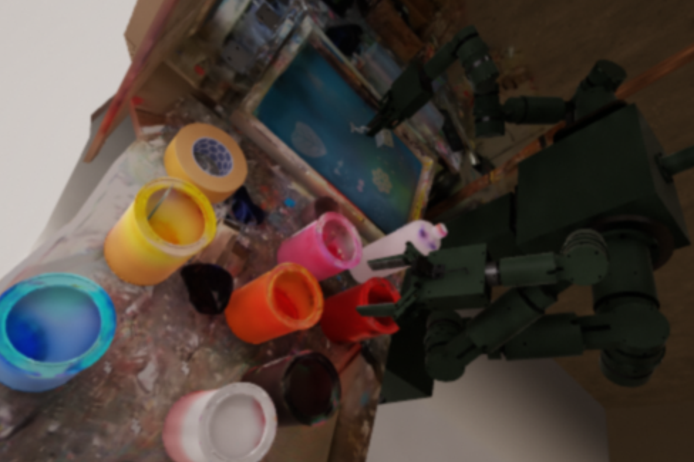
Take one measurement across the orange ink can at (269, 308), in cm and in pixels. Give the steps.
Physical span ≈ 17.0 cm
Endpoints: (230, 328), (318, 284)
Span in pixels = √((318 - 230)² + (328 - 284)²) = 98 px
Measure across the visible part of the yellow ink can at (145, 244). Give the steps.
Physical span ≈ 18.2 cm
Endpoints: (116, 274), (200, 191)
Span in pixels = √((200 - 116)² + (274 - 191)²) = 118 px
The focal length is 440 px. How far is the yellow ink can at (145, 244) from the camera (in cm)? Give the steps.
Distance from the camera = focal length × physical span / span in pixels = 440 × 18.2 / 118 = 67.9 cm
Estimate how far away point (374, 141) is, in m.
1.247
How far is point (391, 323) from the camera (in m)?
0.895
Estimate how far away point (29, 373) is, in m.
0.459
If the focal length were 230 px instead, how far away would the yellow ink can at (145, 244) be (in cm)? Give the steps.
Distance from the camera = focal length × physical span / span in pixels = 230 × 18.2 / 118 = 35.5 cm
